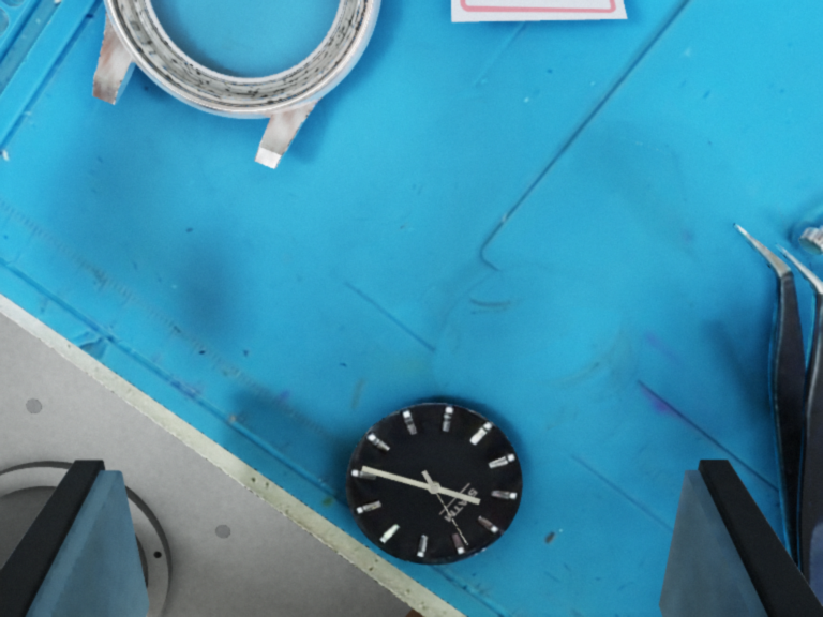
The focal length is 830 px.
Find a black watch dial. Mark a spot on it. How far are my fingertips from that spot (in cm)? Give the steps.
Where the fingertips would meet: at (402, 540), depth ≈ 13.0 cm
Black watch dial: at (410, 464), depth ≈ 15.7 cm
Ahead = object depth - fingertip depth = 15.7 - 13.0 = 2.7 cm
Right of the fingertips ≈ 0.1 cm
Down from the fingertips ≈ -0.7 cm
Total distance = sqrt(ahead^2 + right^2 + down^2) = sqrt(2.7^2 + 0.1^2 + (-0.7)^2) = 2.8 cm
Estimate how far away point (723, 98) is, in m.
0.145
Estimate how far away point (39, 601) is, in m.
0.101
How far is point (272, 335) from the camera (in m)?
0.156
